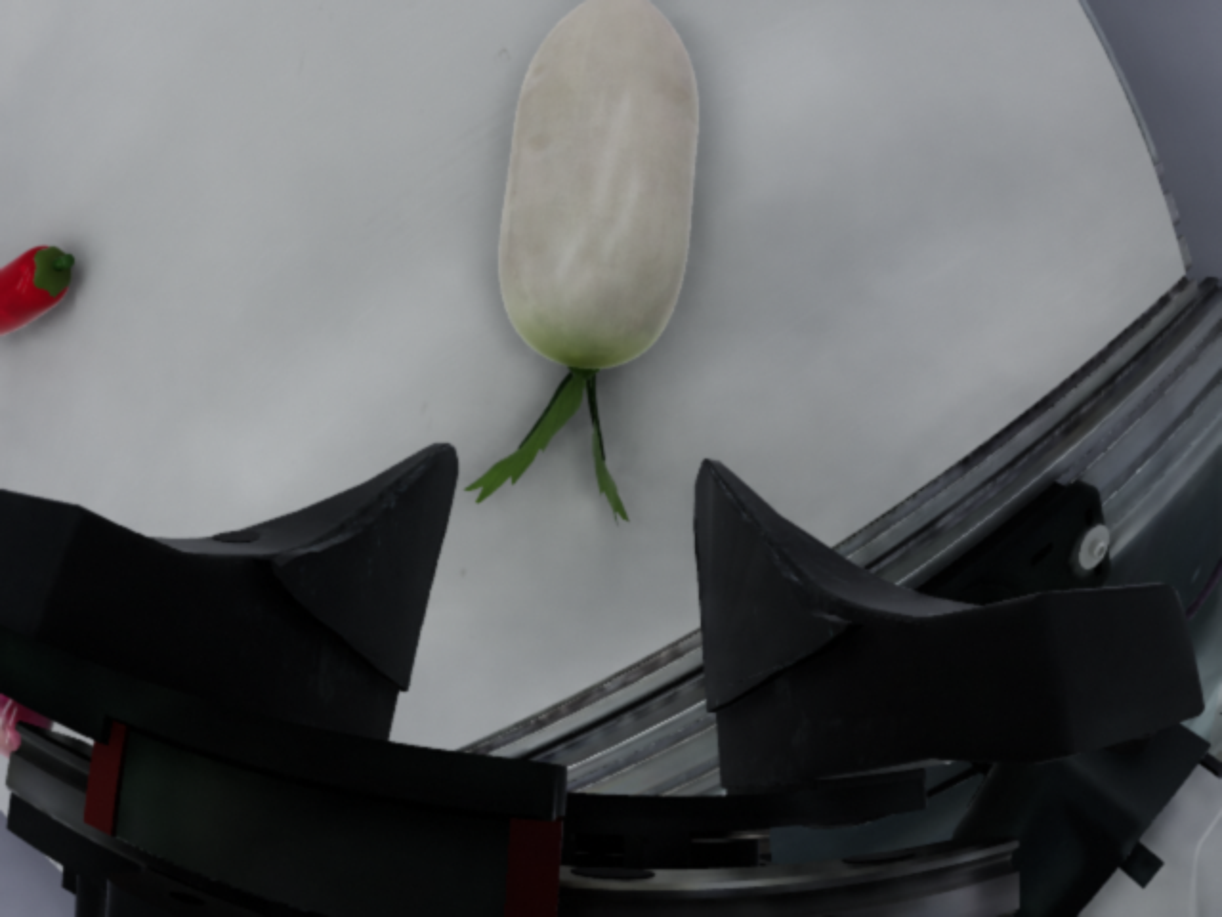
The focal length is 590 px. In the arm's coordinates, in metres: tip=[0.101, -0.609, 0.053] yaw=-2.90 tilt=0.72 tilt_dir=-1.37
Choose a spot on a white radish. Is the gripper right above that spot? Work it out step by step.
White radish: at (617, 201)
Spot straight below the gripper: (578, 395)
Error right in the image: about 0.006 m
Error up in the image: about 0.061 m
Image right, in the arm's axes = (cos(yaw), sin(yaw)) = (cos(-2.90), sin(-2.90)) = (-0.971, -0.239)
Image up, in the arm's axes = (-sin(yaw), cos(yaw)) = (0.239, -0.971)
Move = error right * image right + error up * image up = 0.006 * (-0.971, -0.239) + 0.061 * (0.239, -0.971) = (0.009, -0.061) m
Goal = tip + move = (0.101, -0.609) + (0.009, -0.061) = (0.110, -0.670) m
Length of the move = sqrt(0.009^2 + (-0.061)^2) = 0.062 m
Lined up (within 0.02 m)? 0.062 >= 0.02, so no
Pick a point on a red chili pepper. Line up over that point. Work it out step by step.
Red chili pepper: at (23, 304)
Spot straight below the gripper: (578, 395)
Error right in the image: about -0.258 m
Error up in the image: about 0.035 m
Image right, in the arm's axes = (cos(yaw), sin(yaw)) = (cos(-2.90), sin(-2.90)) = (-0.971, -0.239)
Image up, in the arm's axes = (-sin(yaw), cos(yaw)) = (0.239, -0.971)
Move = error right * image right + error up * image up = -0.258 * (-0.971, -0.239) + 0.035 * (0.239, -0.971) = (0.259, 0.028) m
Goal = tip + move = (0.101, -0.609) + (0.259, 0.028) = (0.360, -0.581) m
Length of the move = sqrt(0.259^2 + 0.028^2) = 0.261 m
Lined up before the move (within 0.02 m)? 0.261 >= 0.02, so no
